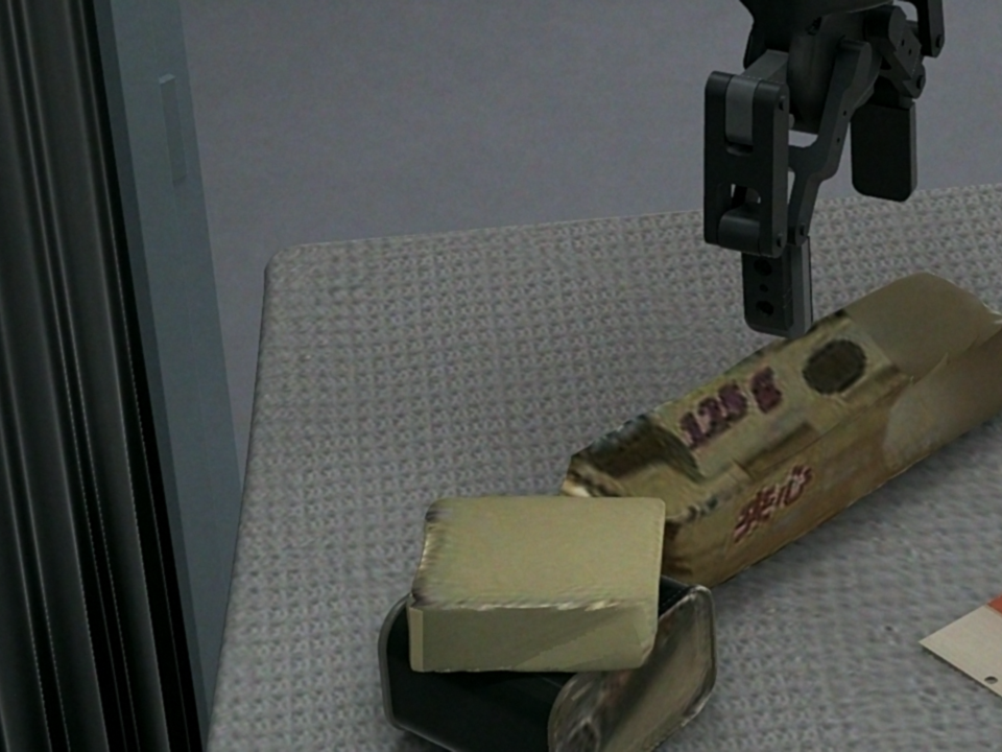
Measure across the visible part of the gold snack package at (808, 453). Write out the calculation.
True size ≈ 7.2 cm
Edges: (752, 354), (842, 511)
Size in pixels = √((842 − 752)² + (511 − 354)²) = 181 px
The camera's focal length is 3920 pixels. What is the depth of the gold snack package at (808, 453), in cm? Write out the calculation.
Distance = focal length × true size ÷ size in pixels = 3920 × 7.2 ÷ 181 = 155.9 cm
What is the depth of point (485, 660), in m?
1.354
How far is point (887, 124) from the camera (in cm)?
134.5
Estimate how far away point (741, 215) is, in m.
1.251
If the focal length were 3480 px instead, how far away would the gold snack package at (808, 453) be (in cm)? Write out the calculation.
Distance = focal length × true size ÷ size in pixels = 3480 × 7.2 ÷ 181 = 138.4 cm
